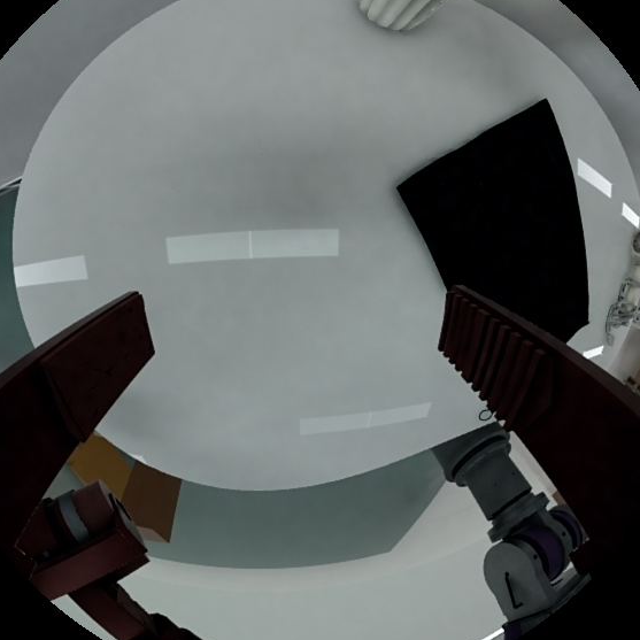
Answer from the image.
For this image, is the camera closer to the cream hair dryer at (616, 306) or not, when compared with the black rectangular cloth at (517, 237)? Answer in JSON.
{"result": false}
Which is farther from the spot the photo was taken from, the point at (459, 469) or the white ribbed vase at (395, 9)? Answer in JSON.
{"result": "point at (459, 469)"}
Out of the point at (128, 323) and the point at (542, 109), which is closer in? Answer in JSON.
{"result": "point at (128, 323)"}
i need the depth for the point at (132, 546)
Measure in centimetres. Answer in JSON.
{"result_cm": 10.7}
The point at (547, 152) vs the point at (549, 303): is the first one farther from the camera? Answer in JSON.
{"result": false}
